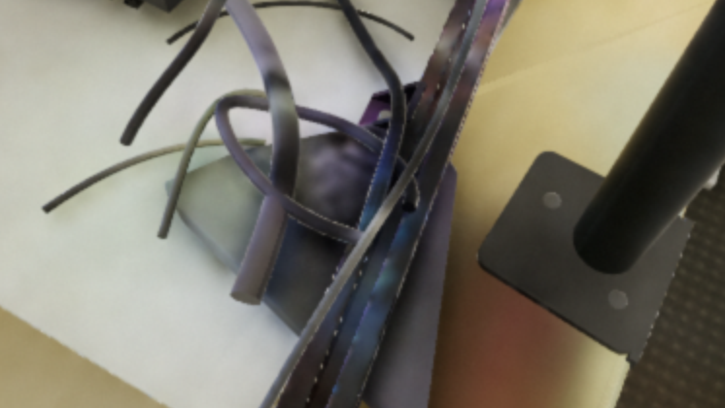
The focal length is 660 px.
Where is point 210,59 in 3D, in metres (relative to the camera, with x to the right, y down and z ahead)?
(-0.074, -0.072, 0.336)

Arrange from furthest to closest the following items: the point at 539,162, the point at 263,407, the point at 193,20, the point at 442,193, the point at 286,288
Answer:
the point at 193,20
the point at 539,162
the point at 442,193
the point at 286,288
the point at 263,407

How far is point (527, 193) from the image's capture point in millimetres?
310

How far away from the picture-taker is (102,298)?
0.900ft

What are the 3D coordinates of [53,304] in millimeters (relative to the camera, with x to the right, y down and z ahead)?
(-118, 38, 273)

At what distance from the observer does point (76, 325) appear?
0.269 meters

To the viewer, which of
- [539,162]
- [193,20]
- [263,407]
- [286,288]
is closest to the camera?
[263,407]

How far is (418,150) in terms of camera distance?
0.218 meters

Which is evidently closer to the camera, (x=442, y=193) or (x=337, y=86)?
(x=442, y=193)

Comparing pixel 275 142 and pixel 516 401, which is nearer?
pixel 516 401

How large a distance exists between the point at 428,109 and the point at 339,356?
11.7 cm

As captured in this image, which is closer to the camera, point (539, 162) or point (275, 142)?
point (275, 142)

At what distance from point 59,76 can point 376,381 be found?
21.1 centimetres

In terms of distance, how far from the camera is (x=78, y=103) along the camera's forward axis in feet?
1.053

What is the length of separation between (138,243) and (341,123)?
9.8cm

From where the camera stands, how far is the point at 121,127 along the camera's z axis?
0.315 metres

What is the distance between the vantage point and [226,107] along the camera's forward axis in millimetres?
298

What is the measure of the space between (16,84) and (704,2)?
38.3cm

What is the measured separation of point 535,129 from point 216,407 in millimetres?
200

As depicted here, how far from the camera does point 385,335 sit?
0.251 m

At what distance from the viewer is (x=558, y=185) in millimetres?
312

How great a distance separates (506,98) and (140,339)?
0.209 m

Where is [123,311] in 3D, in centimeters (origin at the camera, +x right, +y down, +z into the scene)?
(-9.2, 4.2, 27.2)
